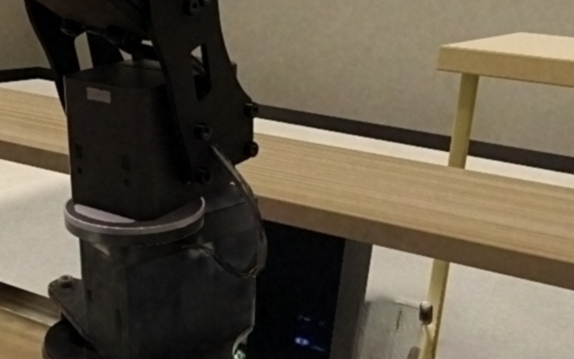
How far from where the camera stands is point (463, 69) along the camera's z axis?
1.100m

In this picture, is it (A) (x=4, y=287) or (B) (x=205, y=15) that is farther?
(A) (x=4, y=287)

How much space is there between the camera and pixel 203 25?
0.618 feet

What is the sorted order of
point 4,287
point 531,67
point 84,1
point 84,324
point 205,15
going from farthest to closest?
point 531,67, point 4,287, point 84,324, point 205,15, point 84,1

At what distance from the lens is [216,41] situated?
195 mm

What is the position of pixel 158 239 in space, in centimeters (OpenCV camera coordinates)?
(-3.3, 1.6, 19.3)

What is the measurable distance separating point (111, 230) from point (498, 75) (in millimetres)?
965

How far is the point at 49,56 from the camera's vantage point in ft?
0.646

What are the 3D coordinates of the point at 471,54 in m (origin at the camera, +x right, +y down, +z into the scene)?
(0.253, -0.173, 1.092)

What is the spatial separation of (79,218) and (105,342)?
0.139 ft

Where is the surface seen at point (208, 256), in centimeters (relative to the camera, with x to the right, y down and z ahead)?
(-2.2, 2.2, 21.4)

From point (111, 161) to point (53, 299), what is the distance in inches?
3.04

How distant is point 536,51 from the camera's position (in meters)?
1.155

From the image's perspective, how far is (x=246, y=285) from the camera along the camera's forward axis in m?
0.229

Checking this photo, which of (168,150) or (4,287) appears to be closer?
(168,150)

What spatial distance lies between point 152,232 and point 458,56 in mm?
966

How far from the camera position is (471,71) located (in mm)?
1097

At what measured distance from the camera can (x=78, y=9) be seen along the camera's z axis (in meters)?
0.172

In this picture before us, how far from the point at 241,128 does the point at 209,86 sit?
0.021m

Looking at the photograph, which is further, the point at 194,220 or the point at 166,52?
the point at 194,220

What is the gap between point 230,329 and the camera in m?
0.229

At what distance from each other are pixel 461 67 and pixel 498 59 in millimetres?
50

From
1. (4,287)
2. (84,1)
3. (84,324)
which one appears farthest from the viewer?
(4,287)
